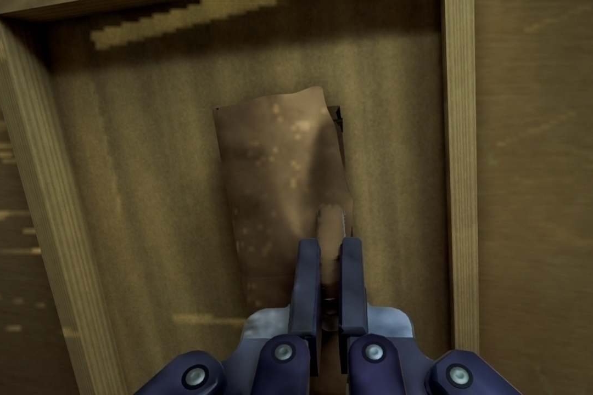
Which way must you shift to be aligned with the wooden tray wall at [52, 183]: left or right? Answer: left
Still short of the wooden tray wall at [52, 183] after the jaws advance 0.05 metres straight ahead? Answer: No
